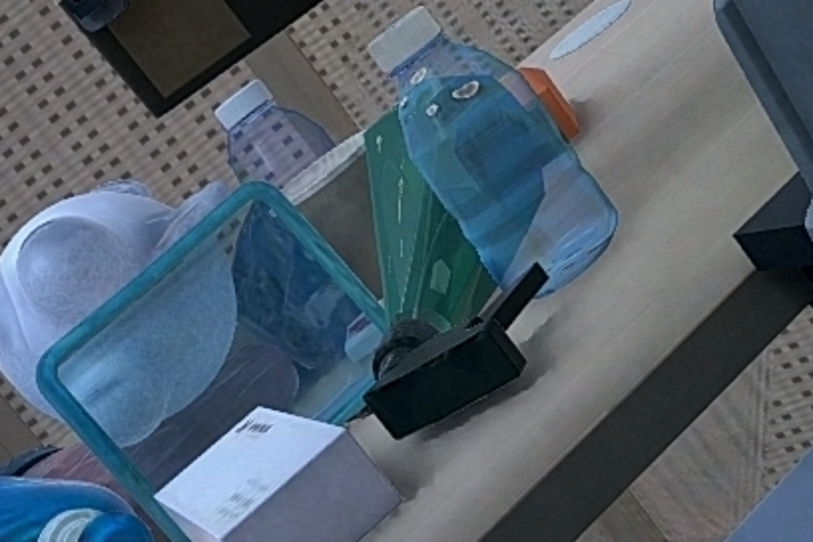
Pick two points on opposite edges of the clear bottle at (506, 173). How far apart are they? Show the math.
Actual size ≈ 11.7 cm
Edges: (420, 49), (577, 276)
Size in the image = √((577 - 420)² + (276 - 49)²) = 276 px
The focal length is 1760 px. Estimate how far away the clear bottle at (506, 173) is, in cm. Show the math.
Distance from the camera = focal length × actual size / size in the image = 1760 × 11.7 / 276 = 74.6 cm
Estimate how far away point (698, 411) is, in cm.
60.6
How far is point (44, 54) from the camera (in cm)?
187.9
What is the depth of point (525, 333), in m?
0.732
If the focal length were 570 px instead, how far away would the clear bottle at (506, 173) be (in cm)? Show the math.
Distance from the camera = focal length × actual size / size in the image = 570 × 11.7 / 276 = 24.2 cm
